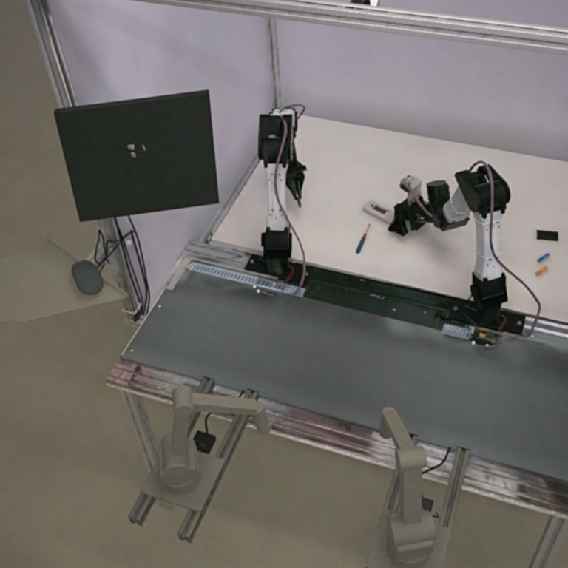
Which is the closer of the two, the white remote control at <384, 217> or the spot at pixel <496, 329>?
spot at pixel <496, 329>

Can you estimate how far the spot at pixel <553, 411> is from the white remote control at <384, 217>? (Unit: metres)
0.8

Out of the spot at pixel <515, 247> and the spot at pixel <553, 411>, which is closer in?
spot at pixel <553, 411>

How far away from the viewer does the spot at pixel <541, 400> sit? (Unit: metres)
1.9

Report the depth value at the spot at pixel <329, 242>. (Unit: metres)
2.3

